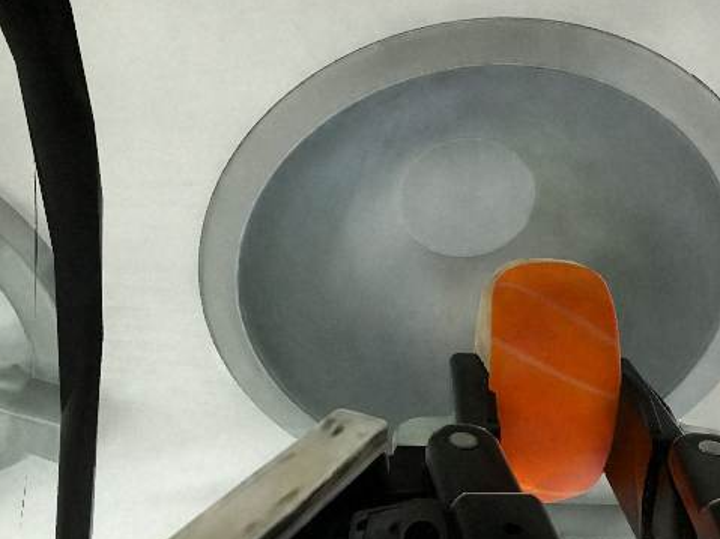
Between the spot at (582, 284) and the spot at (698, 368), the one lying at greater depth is the spot at (698, 368).
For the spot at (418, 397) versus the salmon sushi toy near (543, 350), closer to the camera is the salmon sushi toy near (543, 350).
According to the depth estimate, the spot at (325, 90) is 19.0 centimeters from the camera.
